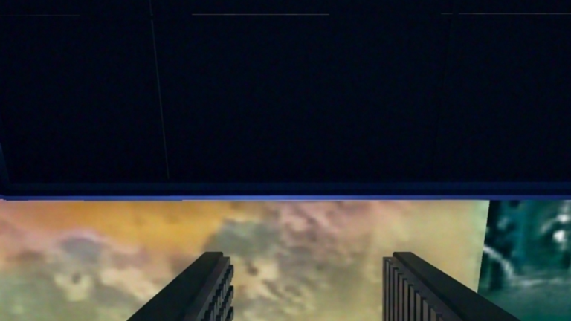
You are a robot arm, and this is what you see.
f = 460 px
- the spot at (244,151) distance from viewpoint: 0.114m
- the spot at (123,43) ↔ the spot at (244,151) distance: 0.037m
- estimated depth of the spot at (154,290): 0.140m
